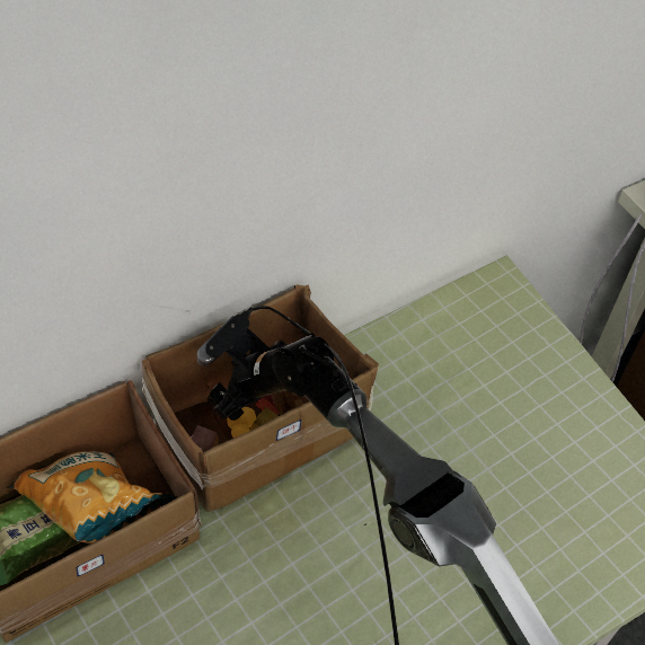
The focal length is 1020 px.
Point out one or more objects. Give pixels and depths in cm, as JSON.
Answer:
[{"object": "orange snack bag", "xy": [88, 488], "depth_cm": 134.5}]

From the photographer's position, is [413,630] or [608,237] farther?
[608,237]

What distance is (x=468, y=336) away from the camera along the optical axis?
5.646 feet

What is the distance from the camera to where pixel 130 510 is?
136.2 centimetres

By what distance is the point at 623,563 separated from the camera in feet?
4.884

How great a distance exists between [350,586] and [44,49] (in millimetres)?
844

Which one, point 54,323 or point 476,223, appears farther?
point 476,223

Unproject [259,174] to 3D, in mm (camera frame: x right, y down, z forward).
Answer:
(-81, -191, 1319)

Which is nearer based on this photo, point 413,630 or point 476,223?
point 413,630

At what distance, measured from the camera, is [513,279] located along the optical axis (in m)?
1.799

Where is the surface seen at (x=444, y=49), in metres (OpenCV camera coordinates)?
(0.159, -0.357, 1.344)

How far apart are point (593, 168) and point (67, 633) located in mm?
1154

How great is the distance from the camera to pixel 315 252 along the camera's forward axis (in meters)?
1.517

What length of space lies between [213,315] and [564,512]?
1.953 ft

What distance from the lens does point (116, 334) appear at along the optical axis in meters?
1.395

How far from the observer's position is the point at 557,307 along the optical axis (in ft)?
7.086

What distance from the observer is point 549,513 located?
1.530m

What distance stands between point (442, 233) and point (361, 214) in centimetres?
22.0
